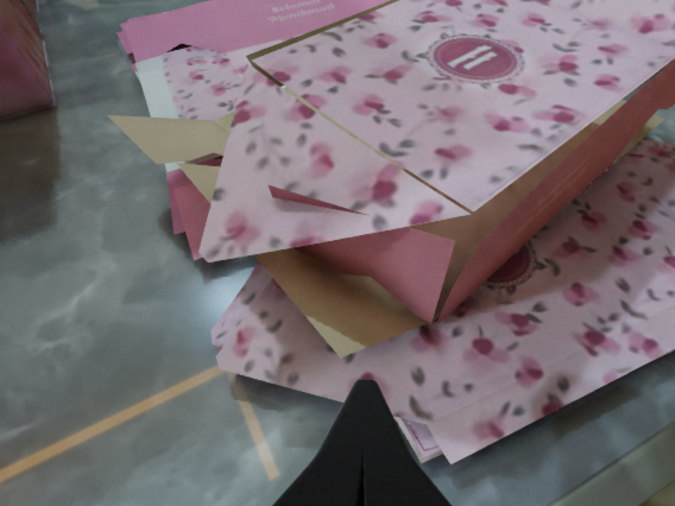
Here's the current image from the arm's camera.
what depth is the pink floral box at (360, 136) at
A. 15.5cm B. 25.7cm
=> A. 15.5cm
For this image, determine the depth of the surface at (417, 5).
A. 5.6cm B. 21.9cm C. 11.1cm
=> B. 21.9cm
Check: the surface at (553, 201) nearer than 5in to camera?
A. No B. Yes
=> A. No
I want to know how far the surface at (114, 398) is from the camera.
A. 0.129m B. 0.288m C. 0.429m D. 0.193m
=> D. 0.193m
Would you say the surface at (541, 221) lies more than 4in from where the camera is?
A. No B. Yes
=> B. Yes
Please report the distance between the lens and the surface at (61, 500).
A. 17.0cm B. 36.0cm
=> A. 17.0cm
